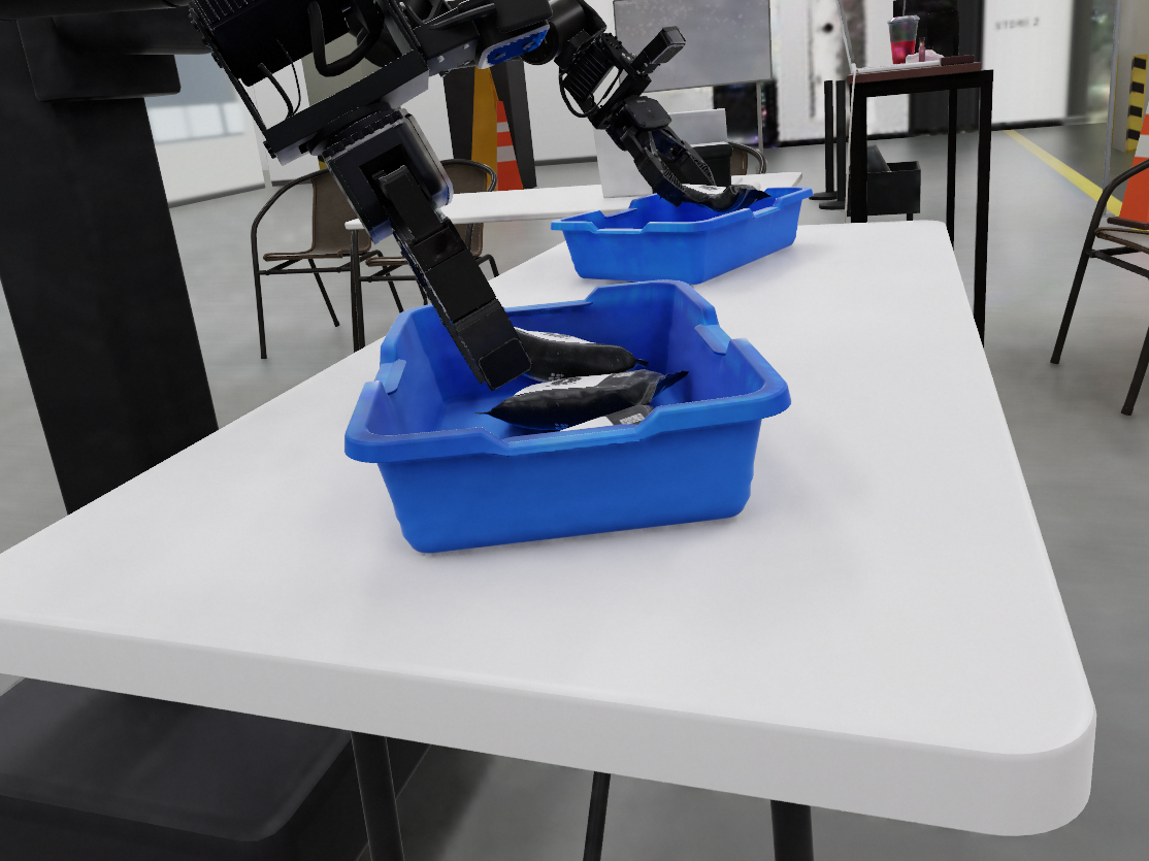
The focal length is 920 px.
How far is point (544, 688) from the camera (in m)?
0.385
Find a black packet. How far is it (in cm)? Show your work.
Position in the image: (625, 388)
Edge pixels: (496, 417), (678, 381)
Apparent size = √((678 − 496)² + (417 − 381)²) = 186 px
Physical size ≈ 13.8 cm
Distance = focal length × physical size / apparent size = 920 × 13.8 / 186 = 68.3 cm
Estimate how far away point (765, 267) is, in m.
1.167
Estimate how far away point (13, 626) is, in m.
0.485
